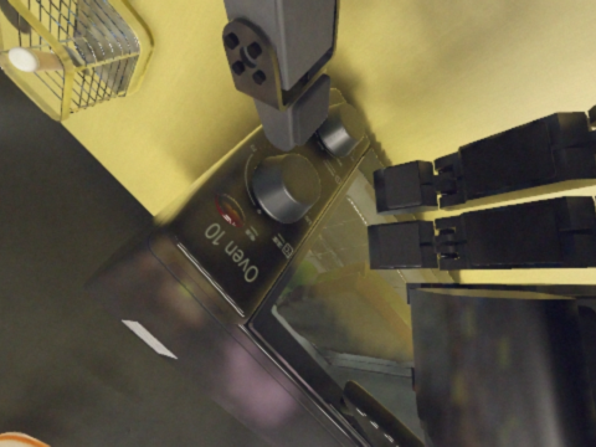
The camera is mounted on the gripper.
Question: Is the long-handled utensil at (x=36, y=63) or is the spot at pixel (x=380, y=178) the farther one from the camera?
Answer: The long-handled utensil at (x=36, y=63) sits farther back.

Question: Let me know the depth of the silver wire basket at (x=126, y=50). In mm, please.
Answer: Depth: 309 mm.

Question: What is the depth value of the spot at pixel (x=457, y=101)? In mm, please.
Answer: 211 mm, roughly.

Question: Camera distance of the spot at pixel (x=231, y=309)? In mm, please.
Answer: Maybe 117 mm.

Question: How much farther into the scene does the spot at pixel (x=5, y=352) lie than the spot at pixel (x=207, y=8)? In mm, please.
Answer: Approximately 135 mm.

